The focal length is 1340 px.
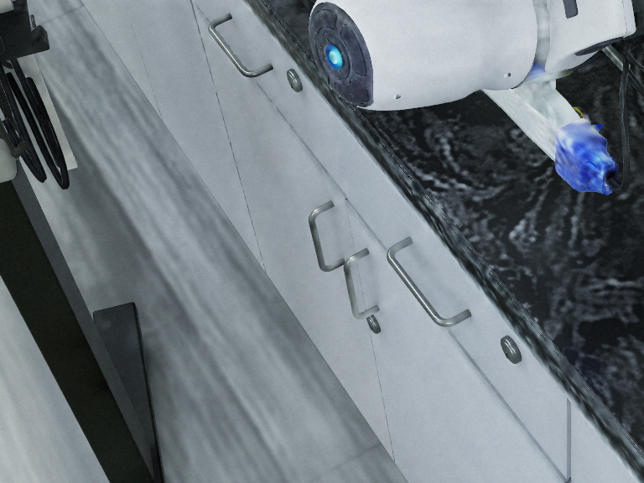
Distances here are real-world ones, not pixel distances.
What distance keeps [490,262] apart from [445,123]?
16.0cm

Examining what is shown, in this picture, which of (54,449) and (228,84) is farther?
(54,449)

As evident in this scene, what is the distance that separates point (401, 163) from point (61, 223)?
4.313ft

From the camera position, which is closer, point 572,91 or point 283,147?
point 572,91

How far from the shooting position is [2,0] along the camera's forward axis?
3.719 ft

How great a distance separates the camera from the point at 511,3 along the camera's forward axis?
87.3 cm

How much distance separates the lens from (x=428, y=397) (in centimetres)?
148.2

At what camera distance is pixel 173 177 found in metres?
2.392

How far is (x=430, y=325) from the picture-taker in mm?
1336

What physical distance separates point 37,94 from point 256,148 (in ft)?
1.781

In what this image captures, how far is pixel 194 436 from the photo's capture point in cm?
204.4

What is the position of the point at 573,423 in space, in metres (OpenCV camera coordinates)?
(0.205, 0.148, 1.089)

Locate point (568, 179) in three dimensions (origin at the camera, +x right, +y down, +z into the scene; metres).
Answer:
(0.177, -0.044, 0.963)

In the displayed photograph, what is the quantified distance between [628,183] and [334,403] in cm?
118.8

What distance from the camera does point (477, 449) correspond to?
4.572 feet

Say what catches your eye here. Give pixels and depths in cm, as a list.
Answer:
- base door [215, 161]: 202.6 cm

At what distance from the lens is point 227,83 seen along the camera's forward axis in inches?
66.46

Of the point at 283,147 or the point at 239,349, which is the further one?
the point at 239,349
